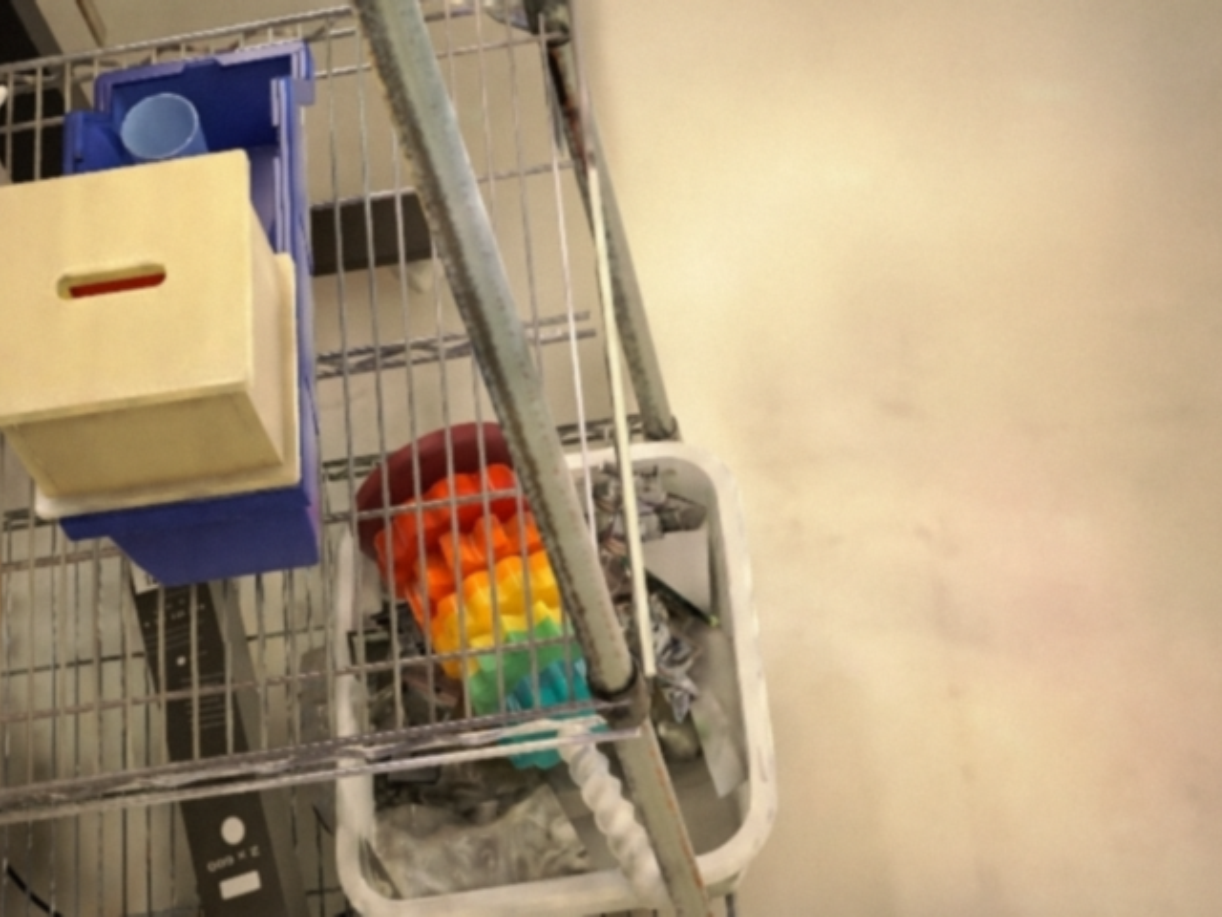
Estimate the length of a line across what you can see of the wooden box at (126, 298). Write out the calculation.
Physical size ≈ 18.4 cm
Edges: (108, 170), (155, 504)
Size in the image = √((155 - 108)² + (504 - 170)²) = 337 px
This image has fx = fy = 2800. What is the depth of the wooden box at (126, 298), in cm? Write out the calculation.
Distance = focal length · physical size / size in the image = 2800 · 18.4 / 337 = 152.9 cm
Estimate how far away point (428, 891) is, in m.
2.044
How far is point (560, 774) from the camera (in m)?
2.091
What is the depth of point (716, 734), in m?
2.075
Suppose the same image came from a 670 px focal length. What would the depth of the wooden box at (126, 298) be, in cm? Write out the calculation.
Distance = focal length · physical size / size in the image = 670 · 18.4 / 337 = 36.6 cm
